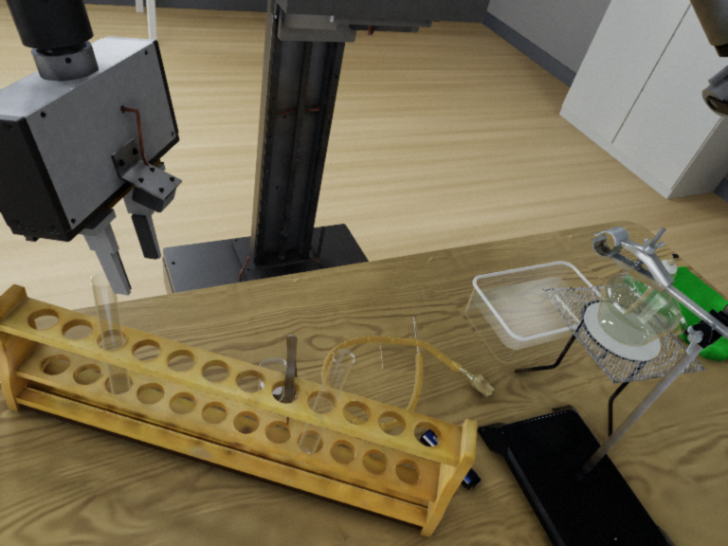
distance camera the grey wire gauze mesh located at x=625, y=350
26.0 inches.
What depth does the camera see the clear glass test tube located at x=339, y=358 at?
20.2 inches.
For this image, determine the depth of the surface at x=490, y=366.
31.1 inches.
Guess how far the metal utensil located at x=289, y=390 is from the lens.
21.7 inches.
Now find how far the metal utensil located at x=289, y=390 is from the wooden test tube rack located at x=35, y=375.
10.8 inches.
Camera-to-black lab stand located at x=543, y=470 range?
25.8 inches.
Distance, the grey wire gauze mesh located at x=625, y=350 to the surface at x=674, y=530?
8.8 inches.
